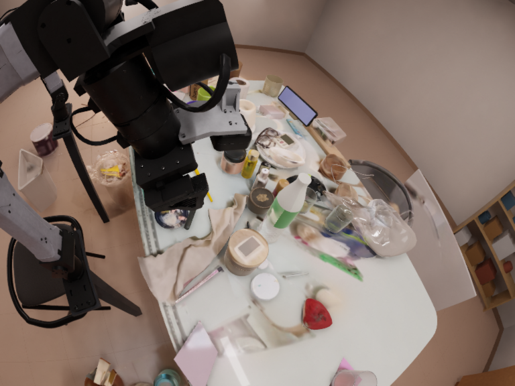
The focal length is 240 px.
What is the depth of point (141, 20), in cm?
12.2
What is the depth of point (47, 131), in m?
1.294
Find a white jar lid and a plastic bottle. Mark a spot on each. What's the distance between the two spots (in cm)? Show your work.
White jar lid: at (266, 290), depth ≈ 52.3 cm
Plastic bottle: at (273, 228), depth ≈ 53.9 cm
Offset in the image plane ≈ 15.0 cm
Depth offset = 53.9 - 52.3 = 1.6 cm
Distance = sqrt(offset in the image plane^2 + depth offset^2) = sqrt(15.0^2 + 1.6^2) = 15.1 cm
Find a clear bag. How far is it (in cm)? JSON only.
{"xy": [376, 220], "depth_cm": 70.4}
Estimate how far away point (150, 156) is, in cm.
21.8
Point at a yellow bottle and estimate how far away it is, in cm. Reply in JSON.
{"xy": [247, 175], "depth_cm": 71.4}
